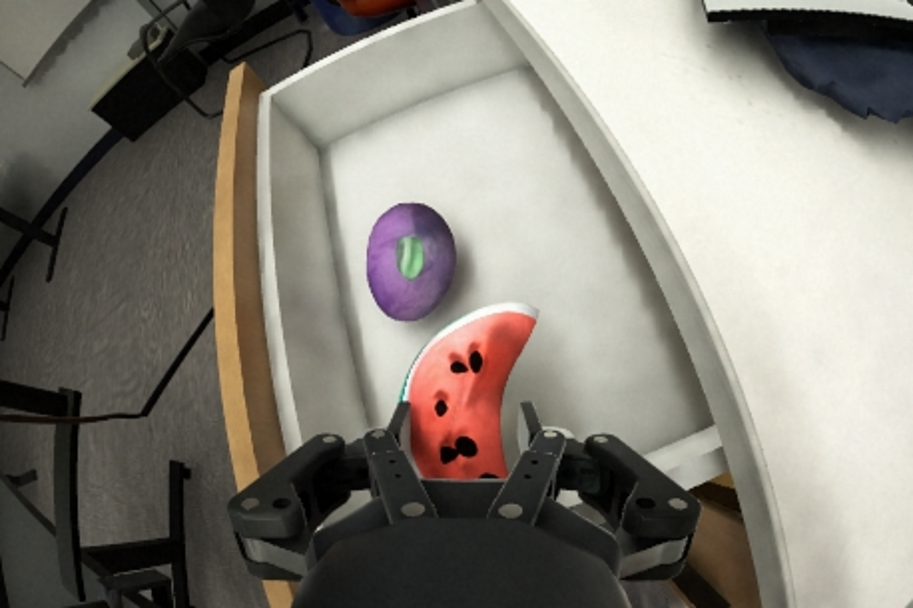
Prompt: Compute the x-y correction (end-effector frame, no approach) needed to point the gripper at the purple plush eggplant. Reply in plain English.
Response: Move 29 mm to the left and 75 mm up.

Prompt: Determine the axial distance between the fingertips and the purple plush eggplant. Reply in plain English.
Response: The purple plush eggplant: 72 mm.

